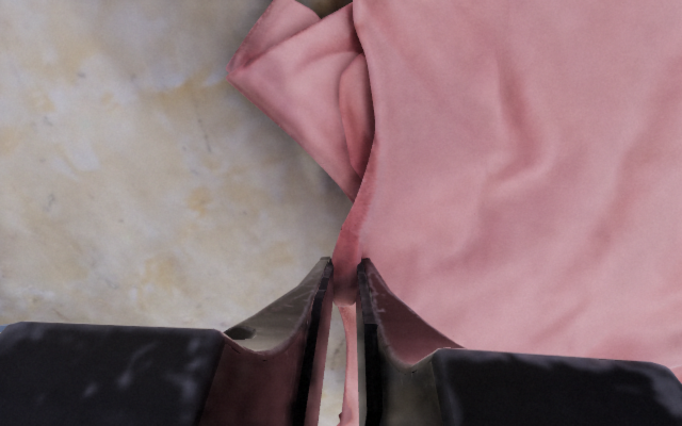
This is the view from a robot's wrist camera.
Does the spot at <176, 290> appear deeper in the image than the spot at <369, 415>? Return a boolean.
True
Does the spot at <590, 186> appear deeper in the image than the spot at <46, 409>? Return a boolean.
True
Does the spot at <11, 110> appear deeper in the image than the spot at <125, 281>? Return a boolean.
False
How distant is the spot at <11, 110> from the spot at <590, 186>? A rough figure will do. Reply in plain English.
Roughly 10 inches.
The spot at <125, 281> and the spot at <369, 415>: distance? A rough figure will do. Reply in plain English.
Approximately 7 inches.
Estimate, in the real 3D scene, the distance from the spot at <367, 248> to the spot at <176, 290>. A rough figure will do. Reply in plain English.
5 inches or so.
